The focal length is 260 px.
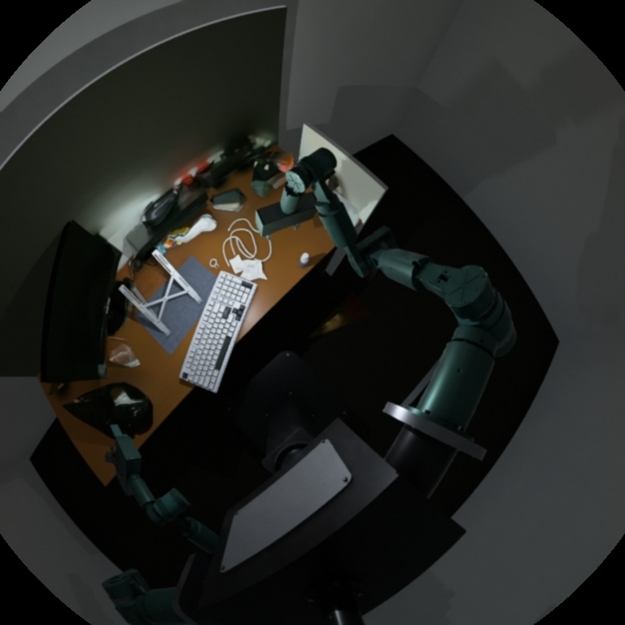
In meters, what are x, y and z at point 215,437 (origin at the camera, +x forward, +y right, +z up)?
(1.499, -0.630, -0.809)

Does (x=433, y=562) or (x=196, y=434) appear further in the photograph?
(x=196, y=434)

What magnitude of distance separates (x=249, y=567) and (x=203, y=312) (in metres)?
0.796

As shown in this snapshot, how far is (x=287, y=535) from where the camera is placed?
0.236 m

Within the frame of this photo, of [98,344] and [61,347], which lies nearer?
[61,347]

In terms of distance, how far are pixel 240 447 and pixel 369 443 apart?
0.857 metres

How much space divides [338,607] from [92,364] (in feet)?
3.147

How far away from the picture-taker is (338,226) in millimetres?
534

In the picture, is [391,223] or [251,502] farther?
[391,223]

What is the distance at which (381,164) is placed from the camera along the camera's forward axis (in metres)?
2.029

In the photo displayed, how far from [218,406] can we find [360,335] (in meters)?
1.039

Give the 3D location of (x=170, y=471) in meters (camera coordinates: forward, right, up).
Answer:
(1.403, -0.978, -1.096)

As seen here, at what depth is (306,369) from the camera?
127.5 cm

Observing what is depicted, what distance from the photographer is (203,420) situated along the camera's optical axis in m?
1.508

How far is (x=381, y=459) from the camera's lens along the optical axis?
0.262 metres

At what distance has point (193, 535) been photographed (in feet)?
1.401

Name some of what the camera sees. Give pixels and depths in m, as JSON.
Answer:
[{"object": "white keyboard", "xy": [228, 286], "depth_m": 0.907}, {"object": "dark angular container", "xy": [272, 172], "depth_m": 0.957}, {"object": "silver folding laptop stand", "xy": [155, 320], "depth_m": 0.830}, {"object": "long black box", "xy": [196, 195], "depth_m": 0.836}, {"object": "crumpled white yellow packet", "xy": [168, 242], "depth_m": 0.863}, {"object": "black monitor", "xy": [83, 310], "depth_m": 0.633}]

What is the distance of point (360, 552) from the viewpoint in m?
0.195
